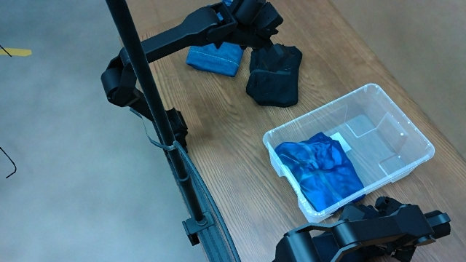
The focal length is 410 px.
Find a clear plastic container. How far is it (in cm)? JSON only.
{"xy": [394, 144], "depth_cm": 119.5}
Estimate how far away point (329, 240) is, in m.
1.046
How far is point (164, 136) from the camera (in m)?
0.724
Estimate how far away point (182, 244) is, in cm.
189.1
